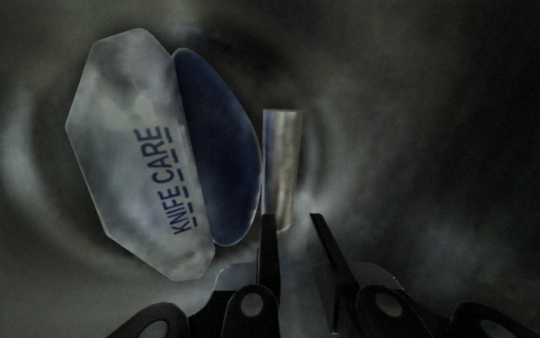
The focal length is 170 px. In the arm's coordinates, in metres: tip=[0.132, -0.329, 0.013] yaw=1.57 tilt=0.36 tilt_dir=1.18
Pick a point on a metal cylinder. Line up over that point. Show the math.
Metal cylinder: pixel (275, 192)
Where the gripper would land: (276, 207)
Error right in the picture ~ -0.001 m
Error up in the picture ~ 0.011 m
Picture right, in the arm's axes = (cos(yaw), sin(yaw)) = (cos(1.57), sin(1.57)) = (0.001, 1.000)
Picture up, in the arm's axes = (-sin(yaw), cos(yaw)) = (-1.000, 0.001)
Move = error right * picture right + error up * picture up = -0.001 * (0.001, 1.000) + 0.011 * (-1.000, 0.001) = (-0.011, -0.001) m
Target = tip + move = (0.132, -0.329) + (-0.011, -0.001) = (0.121, -0.330) m
Length of the move = sqrt((-0.011)**2 + (-0.001)**2) = 0.011 m
Lined up before moving (within 0.02 m)? 0.011 < 0.02, so yes
